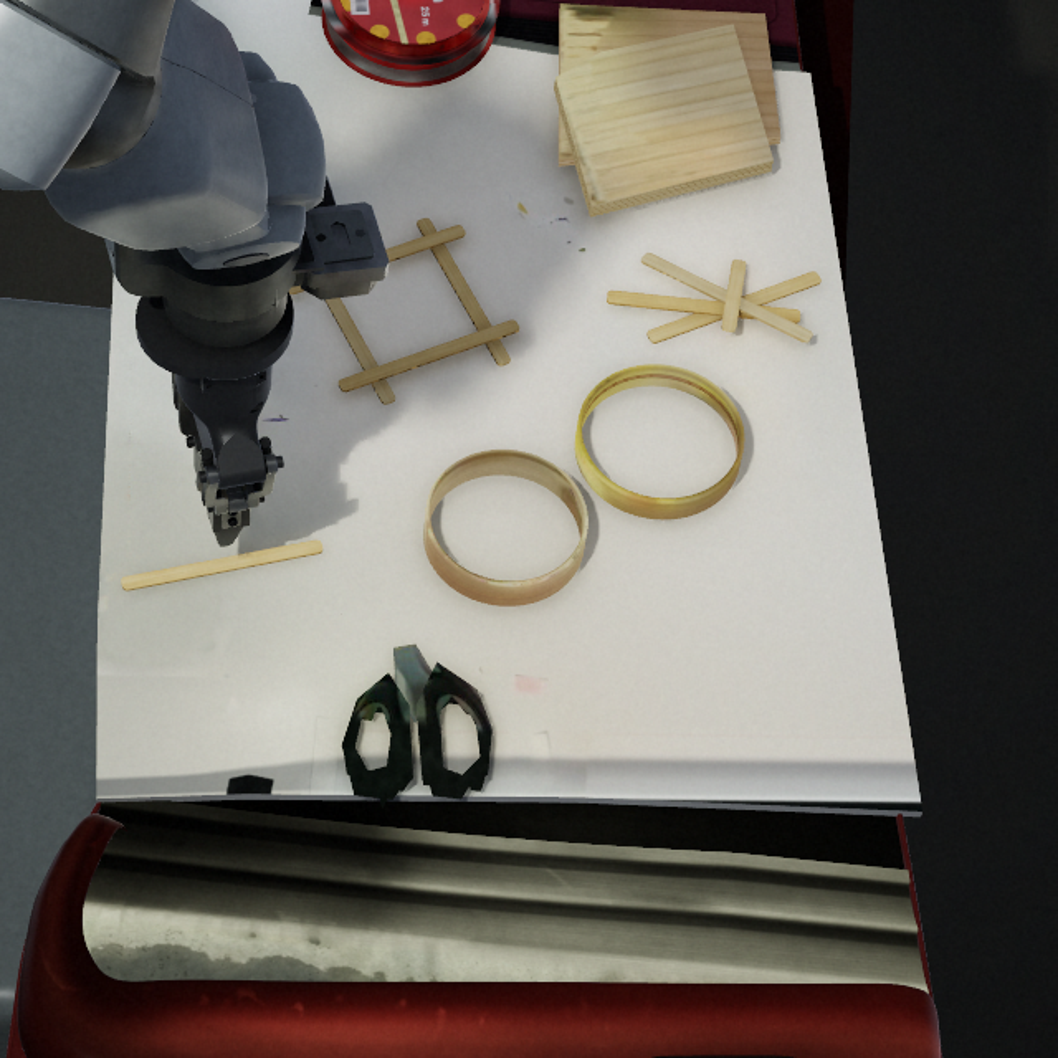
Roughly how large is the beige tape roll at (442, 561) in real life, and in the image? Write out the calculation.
Physical size ≈ 9.2 cm
Edge pixels: (423, 528), (588, 528)
Size in the image = 588 - 423 = 165 px
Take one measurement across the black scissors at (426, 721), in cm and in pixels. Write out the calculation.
Physical size ≈ 7.7 cm
Edge pixels: (345, 732), (487, 714)
Size in the image = √((487 - 345)² + (732 - 714)²) = 143 px
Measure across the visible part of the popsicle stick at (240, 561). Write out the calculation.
Physical size ≈ 11.3 cm
Edge pixels: (120, 584), (322, 546)
Size in the image = √((322 - 120)² + (584 - 546)²) = 206 px
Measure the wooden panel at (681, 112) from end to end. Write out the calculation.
Physical size ≈ 11.9 cm
Edge pixels: (569, 141), (753, 94)
Size in the image = √((753 - 569)² + (141 - 94)²) = 190 px
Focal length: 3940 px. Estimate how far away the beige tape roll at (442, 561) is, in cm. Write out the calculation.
Depth = focal length · physical size / size in the image = 3940 · 9.2 / 165 = 219.7 cm
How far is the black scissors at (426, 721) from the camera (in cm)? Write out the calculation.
Depth = focal length · physical size / size in the image = 3940 · 7.7 / 143 = 212.2 cm
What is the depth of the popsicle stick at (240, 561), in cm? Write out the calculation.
Depth = focal length · physical size / size in the image = 3940 · 11.3 / 206 = 216.1 cm
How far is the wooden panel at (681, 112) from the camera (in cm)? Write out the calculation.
Depth = focal length · physical size / size in the image = 3940 · 11.9 / 190 = 246.8 cm
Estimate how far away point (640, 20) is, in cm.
240.2
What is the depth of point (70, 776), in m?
2.599
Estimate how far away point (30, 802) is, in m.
2.585
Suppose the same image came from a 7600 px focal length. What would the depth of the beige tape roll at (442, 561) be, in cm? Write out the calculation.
Depth = focal length · physical size / size in the image = 7600 · 9.2 / 165 = 423.8 cm
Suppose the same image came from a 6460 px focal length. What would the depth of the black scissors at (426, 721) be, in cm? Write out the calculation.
Depth = focal length · physical size / size in the image = 6460 · 7.7 / 143 = 347.8 cm
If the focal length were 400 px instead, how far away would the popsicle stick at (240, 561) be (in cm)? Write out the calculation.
Depth = focal length · physical size / size in the image = 400 · 11.3 / 206 = 21.9 cm
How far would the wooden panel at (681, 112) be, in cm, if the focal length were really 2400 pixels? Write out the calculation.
Depth = focal length · physical size / size in the image = 2400 · 11.9 / 190 = 150.3 cm
